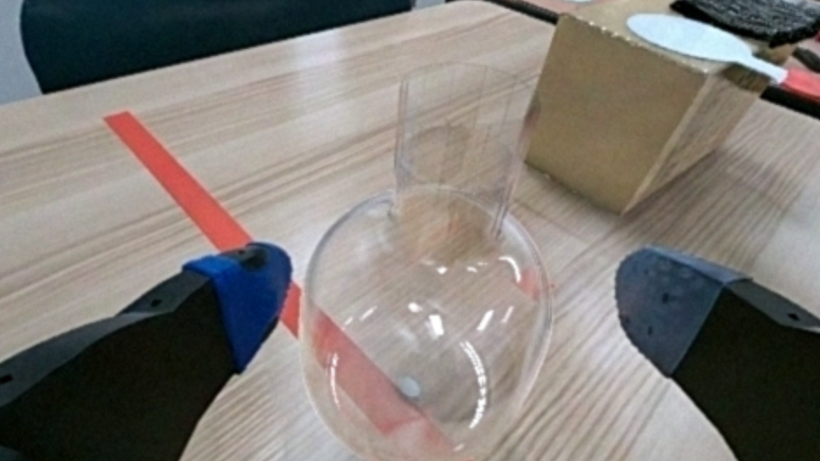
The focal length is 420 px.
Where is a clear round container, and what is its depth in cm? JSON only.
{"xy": [459, 349], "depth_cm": 11.3}
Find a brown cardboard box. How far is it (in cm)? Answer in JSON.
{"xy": [610, 144], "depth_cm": 27.6}
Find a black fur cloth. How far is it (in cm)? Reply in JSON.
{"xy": [756, 18], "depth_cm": 28.1}
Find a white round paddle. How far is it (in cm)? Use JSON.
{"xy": [680, 42], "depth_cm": 24.3}
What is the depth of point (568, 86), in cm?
28.0
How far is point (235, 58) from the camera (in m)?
0.429
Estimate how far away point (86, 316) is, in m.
0.211
